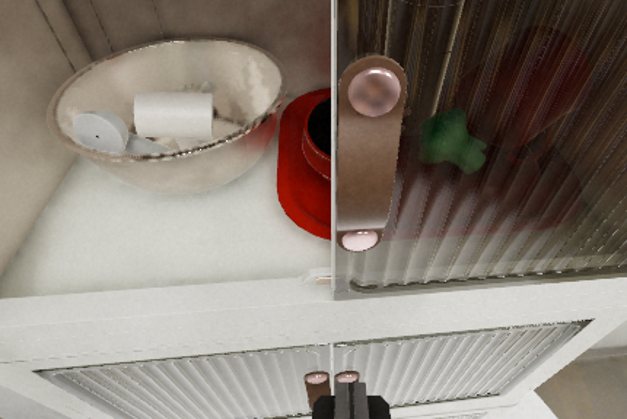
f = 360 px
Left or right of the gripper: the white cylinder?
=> left
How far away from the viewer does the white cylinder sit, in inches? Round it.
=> 10
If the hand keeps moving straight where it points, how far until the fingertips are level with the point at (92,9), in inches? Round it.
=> 9
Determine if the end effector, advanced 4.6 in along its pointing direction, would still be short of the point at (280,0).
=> yes
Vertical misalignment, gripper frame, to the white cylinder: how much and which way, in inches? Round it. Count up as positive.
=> 5
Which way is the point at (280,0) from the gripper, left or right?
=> left
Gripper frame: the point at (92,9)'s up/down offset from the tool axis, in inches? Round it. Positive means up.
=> 9
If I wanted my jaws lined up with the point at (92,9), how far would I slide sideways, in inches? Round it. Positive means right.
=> -9
